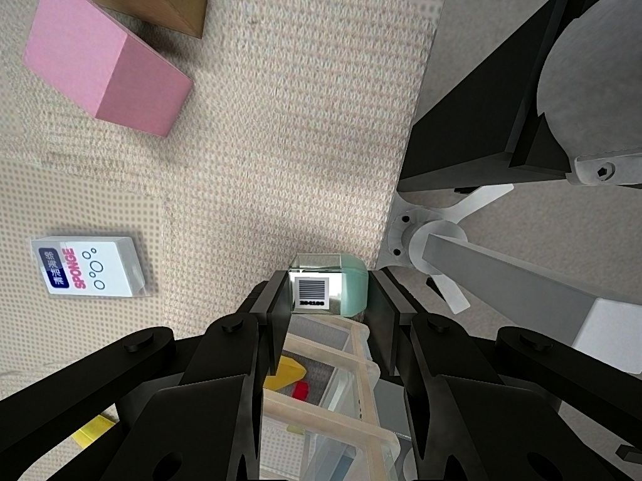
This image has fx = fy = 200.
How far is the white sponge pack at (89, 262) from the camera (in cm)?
26.9
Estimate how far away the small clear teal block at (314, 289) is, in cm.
9.4
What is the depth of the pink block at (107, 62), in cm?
16.3
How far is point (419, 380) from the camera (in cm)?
4.9
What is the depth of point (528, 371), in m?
0.041
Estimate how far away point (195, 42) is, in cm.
20.9
